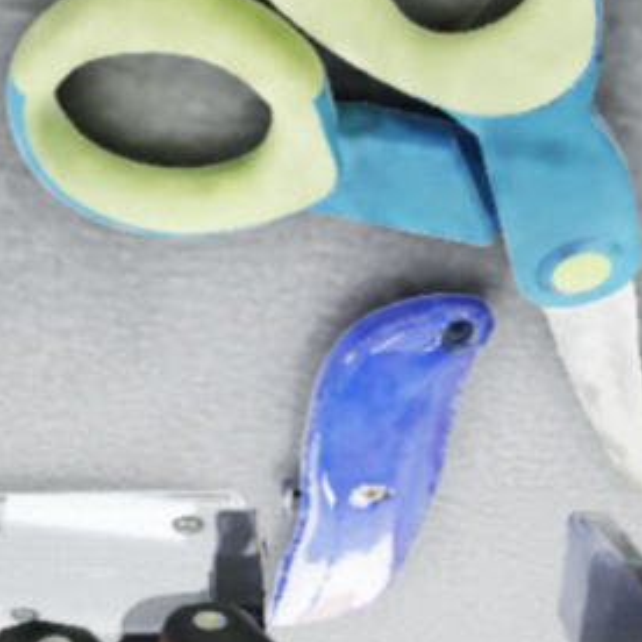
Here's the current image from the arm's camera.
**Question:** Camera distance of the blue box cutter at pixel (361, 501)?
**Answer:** 0.223 m

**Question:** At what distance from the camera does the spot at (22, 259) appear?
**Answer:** 0.178 m

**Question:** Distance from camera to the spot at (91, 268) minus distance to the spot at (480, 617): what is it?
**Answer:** -0.122 m

